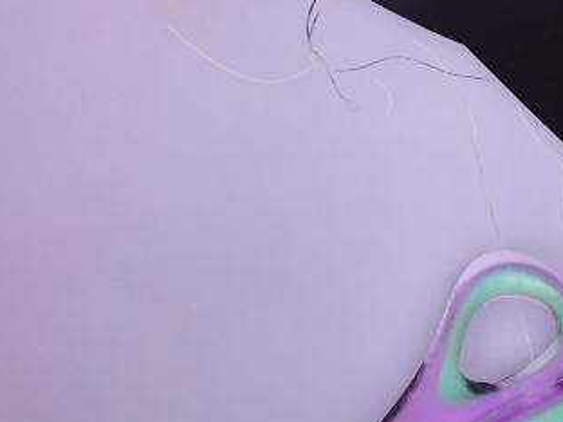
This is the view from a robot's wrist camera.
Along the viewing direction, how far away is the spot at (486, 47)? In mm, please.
272
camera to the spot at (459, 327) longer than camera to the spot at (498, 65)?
no
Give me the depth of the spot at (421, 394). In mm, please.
219
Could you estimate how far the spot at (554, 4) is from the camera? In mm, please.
279
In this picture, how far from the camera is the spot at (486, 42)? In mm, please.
273
